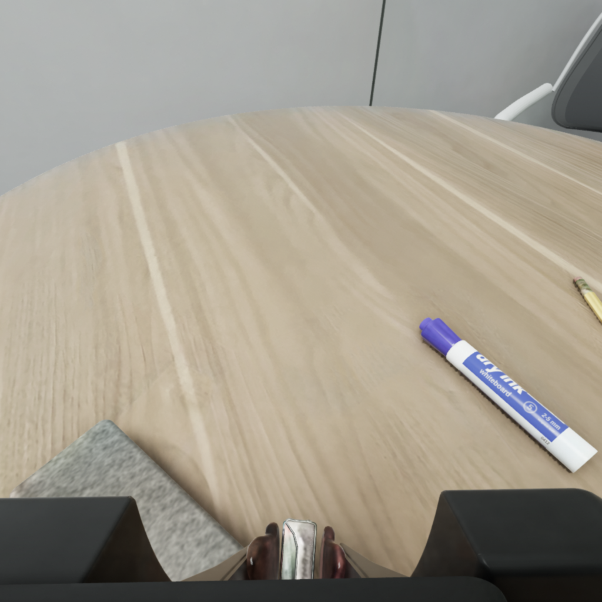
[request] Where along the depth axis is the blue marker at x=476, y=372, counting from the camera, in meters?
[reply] 0.248 m
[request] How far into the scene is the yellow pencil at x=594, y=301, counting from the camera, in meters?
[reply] 0.311 m
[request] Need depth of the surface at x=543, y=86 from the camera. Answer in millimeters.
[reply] 918 mm
